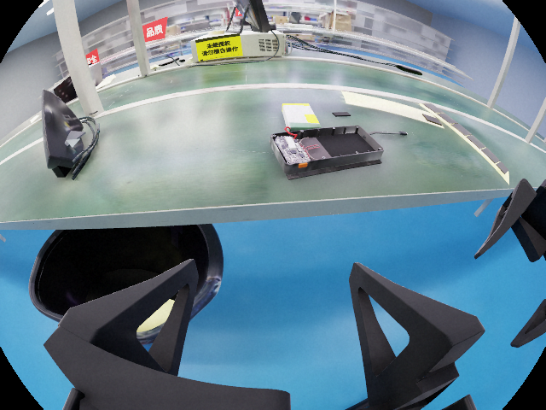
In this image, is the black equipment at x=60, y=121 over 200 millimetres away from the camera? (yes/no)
Yes

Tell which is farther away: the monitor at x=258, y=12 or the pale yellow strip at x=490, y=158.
The monitor

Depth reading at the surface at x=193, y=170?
~294 millimetres

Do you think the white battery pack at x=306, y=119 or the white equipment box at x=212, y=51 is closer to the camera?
The white battery pack

